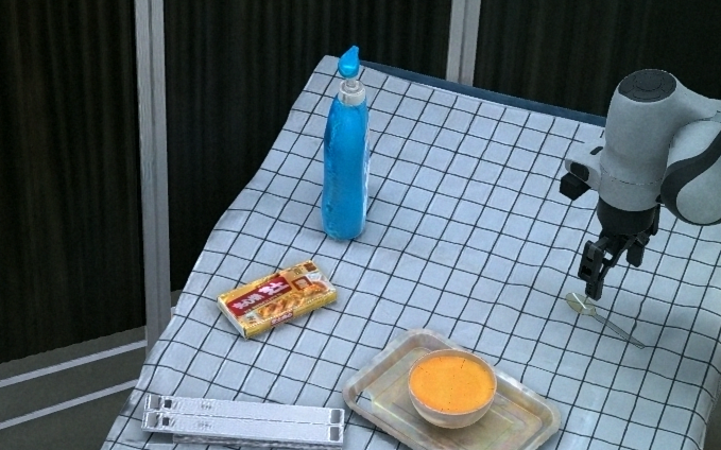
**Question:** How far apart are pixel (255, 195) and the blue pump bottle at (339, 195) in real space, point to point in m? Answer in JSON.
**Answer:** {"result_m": 0.17}

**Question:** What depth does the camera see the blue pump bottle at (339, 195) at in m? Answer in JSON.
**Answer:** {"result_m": 3.06}

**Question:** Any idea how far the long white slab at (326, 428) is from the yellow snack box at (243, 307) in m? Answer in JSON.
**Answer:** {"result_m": 0.24}

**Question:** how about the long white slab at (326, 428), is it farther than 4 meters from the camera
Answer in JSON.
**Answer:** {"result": false}

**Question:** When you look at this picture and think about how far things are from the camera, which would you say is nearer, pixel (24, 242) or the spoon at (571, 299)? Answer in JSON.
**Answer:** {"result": "spoon at (571, 299)"}

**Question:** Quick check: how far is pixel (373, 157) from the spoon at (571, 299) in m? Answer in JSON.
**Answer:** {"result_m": 0.40}

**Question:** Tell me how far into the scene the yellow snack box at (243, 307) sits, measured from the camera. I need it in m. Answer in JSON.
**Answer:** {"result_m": 2.98}

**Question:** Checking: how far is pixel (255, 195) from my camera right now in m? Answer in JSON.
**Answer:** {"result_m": 3.18}

